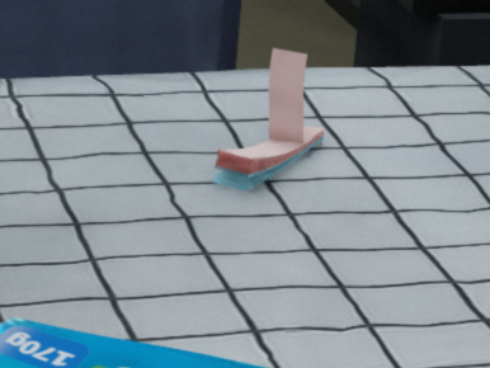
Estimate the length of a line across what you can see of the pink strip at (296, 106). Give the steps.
Real size ≈ 4.1 cm
Edge pixels: (296, 142), (297, 52)
Size in pixels = √((297 - 296)² + (142 - 52)²) = 90 px
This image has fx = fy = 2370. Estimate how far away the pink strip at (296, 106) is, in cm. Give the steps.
Distance from the camera = focal length · real size / size in pixels = 2370 · 4.1 / 90 = 108.0 cm
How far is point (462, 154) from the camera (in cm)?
109.8
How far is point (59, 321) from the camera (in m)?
0.911
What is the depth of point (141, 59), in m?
1.326
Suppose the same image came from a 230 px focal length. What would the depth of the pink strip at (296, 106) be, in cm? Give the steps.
Distance from the camera = focal length · real size / size in pixels = 230 · 4.1 / 90 = 10.5 cm
